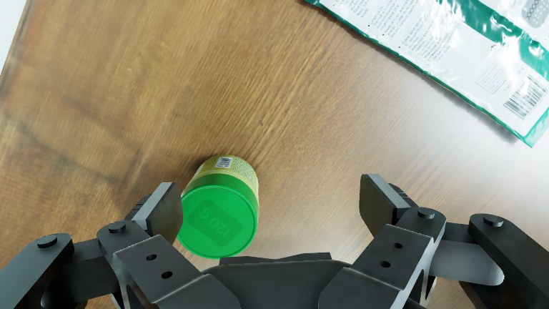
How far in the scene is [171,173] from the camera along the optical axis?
316 mm

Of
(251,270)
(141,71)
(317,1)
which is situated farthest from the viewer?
(141,71)

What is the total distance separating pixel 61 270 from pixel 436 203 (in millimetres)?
345

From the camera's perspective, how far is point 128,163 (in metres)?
0.31

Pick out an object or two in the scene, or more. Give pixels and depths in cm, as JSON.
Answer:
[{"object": "green lidded jar", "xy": [227, 162], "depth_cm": 28.3}]

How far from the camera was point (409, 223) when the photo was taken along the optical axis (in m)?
0.10

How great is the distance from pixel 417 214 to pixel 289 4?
23.1 centimetres

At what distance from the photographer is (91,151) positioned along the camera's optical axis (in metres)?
0.31

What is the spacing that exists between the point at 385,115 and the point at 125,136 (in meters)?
0.26

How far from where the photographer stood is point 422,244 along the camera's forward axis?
0.254 ft

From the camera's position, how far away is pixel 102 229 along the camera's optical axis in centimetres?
9.9

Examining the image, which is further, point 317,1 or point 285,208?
point 285,208

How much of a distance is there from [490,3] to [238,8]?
0.705ft

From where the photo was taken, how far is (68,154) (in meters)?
0.31

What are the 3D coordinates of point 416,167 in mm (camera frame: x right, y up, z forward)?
(150, -14, 323)

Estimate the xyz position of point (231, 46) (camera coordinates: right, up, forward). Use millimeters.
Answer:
(-39, 99, 280)

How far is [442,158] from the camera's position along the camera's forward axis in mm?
321

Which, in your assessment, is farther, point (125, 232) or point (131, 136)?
point (131, 136)
